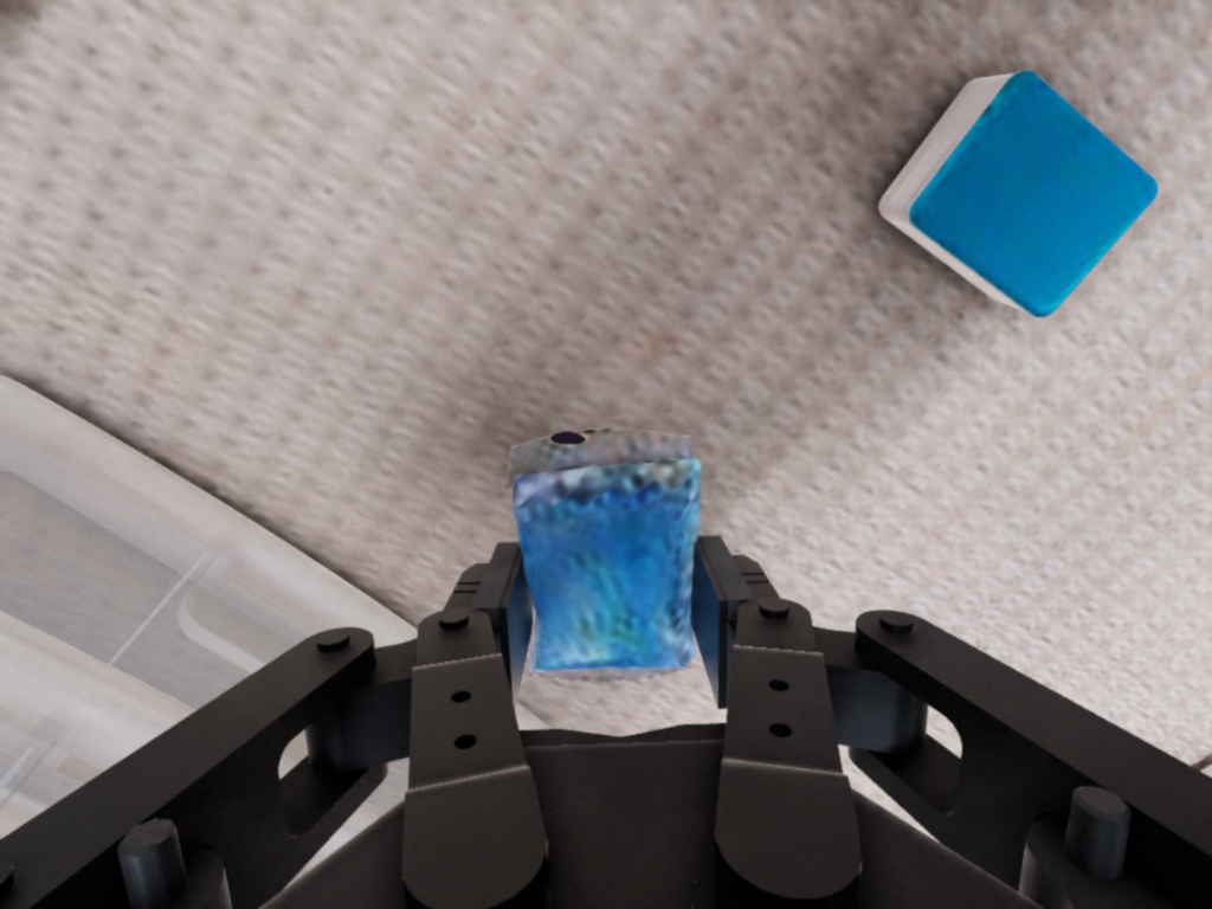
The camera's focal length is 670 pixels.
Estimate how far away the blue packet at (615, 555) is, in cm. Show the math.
Real span ≈ 3.8 cm
Opposite edges: (523, 555), (693, 555)
Apparent span = 693 - 523 = 170 px
Distance = focal length × real span / apparent span = 670 × 3.8 / 170 = 15.0 cm
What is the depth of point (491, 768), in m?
0.069
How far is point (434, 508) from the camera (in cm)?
19.1
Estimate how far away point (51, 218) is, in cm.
15.3
